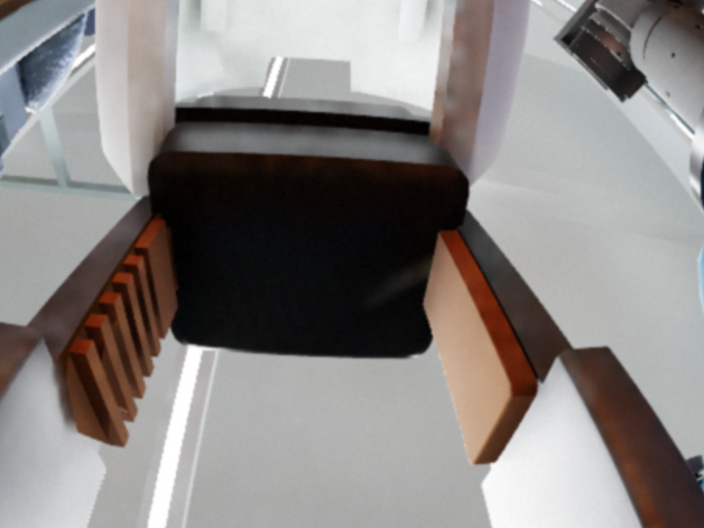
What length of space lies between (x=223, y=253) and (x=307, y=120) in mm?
25

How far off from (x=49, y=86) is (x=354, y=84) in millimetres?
382

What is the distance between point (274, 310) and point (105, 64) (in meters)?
0.06

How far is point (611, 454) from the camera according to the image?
0.089 ft

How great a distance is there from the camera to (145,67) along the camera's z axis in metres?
0.06

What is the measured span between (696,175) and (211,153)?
0.31 meters

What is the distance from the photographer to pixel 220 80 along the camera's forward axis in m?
0.15

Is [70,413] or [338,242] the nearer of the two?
[70,413]

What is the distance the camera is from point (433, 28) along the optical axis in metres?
0.14

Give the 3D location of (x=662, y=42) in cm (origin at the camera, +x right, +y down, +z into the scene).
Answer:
(26.4, -17.4, 26.4)

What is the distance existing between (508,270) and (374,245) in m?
0.02

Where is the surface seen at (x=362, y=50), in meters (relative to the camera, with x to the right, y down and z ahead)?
(0.006, -0.084, 0.158)

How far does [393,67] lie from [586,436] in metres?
0.15

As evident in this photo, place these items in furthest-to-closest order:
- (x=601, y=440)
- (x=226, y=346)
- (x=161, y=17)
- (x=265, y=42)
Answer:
(x=265, y=42)
(x=226, y=346)
(x=161, y=17)
(x=601, y=440)

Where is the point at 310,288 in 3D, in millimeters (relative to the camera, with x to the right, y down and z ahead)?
(-7, 4, 69)

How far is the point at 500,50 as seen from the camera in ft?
0.21

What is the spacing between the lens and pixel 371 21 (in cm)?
14.9

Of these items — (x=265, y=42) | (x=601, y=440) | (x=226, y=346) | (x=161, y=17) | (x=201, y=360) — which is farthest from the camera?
(x=201, y=360)

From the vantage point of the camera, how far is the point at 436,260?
6.6 centimetres

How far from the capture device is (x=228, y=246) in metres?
0.06

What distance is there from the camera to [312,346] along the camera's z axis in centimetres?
7.6

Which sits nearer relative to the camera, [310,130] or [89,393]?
[89,393]
